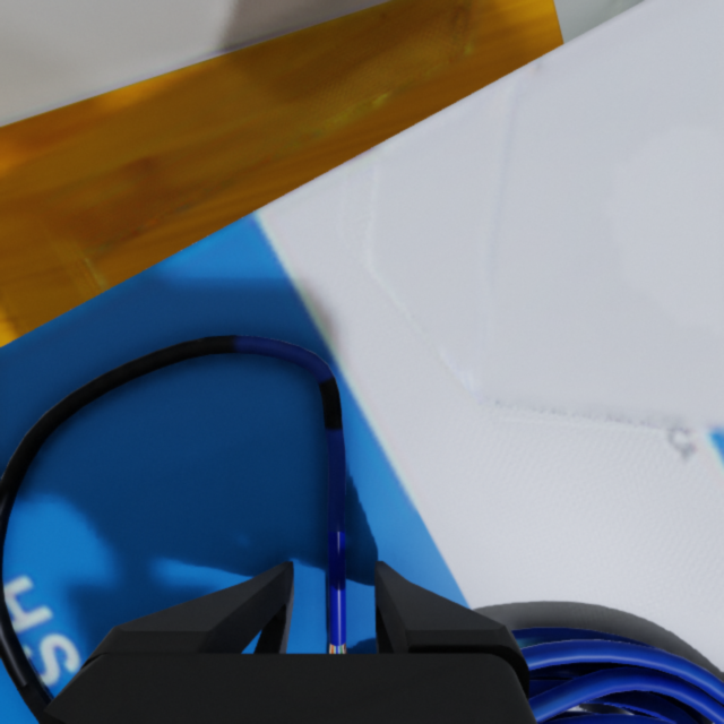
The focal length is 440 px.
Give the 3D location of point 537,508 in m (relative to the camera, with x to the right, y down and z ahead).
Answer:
(0.060, 0.050, 0.149)

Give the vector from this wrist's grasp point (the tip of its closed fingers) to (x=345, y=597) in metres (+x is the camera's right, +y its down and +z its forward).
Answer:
(0.004, 0.007, 0.002)

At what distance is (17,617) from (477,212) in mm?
211

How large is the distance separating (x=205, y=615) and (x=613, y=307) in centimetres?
14.2

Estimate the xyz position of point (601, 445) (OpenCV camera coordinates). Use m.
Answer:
(0.080, 0.028, 0.146)

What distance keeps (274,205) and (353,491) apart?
97 mm

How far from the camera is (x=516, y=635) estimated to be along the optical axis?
5.88 inches

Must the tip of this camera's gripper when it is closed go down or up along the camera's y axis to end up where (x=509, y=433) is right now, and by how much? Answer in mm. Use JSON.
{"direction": "up", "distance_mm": 50}

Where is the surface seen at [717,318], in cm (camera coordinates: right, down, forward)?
(11.5, -1.4, 14.2)

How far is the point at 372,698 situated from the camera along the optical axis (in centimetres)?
6.5

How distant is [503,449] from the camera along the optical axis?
0.482 feet

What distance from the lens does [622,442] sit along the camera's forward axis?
14.6cm

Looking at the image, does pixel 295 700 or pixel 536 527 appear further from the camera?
pixel 536 527

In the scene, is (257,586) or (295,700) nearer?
(295,700)

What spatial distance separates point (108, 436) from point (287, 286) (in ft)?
0.26

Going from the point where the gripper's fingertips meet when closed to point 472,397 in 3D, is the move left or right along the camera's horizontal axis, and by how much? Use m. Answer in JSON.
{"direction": "right", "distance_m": 0.046}

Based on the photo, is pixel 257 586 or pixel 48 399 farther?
pixel 48 399

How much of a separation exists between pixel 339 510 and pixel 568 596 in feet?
0.28

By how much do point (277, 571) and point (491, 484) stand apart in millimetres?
74

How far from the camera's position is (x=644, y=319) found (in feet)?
0.47

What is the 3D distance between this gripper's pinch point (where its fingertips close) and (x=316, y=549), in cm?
1.1

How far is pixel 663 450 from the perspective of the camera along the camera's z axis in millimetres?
147

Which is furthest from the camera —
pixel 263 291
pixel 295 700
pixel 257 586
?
pixel 263 291

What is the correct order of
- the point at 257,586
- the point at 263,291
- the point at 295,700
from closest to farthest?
1. the point at 295,700
2. the point at 257,586
3. the point at 263,291

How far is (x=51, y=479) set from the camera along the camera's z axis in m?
0.15

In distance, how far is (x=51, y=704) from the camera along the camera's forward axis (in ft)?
0.21

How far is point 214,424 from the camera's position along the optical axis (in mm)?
147
